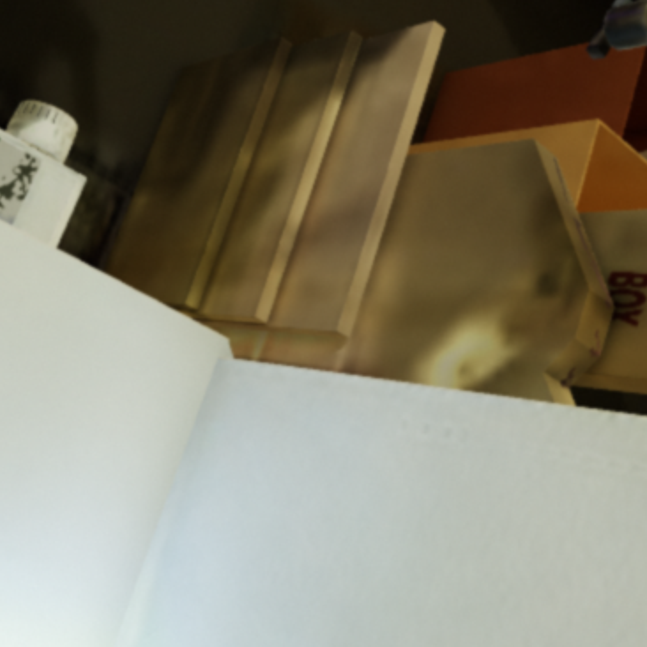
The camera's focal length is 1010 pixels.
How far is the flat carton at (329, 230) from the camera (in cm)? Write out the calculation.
Real size ≈ 42.4 cm
Endpoints: (268, 332), (440, 49)
Size in pixels = √((440 − 268)² + (332 − 49)²) = 331 px
Distance from the camera = focal length × real size / size in pixels = 1010 × 42.4 / 331 = 129.4 cm
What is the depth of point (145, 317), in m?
0.76
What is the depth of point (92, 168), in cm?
162.3
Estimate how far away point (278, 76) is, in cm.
148.9
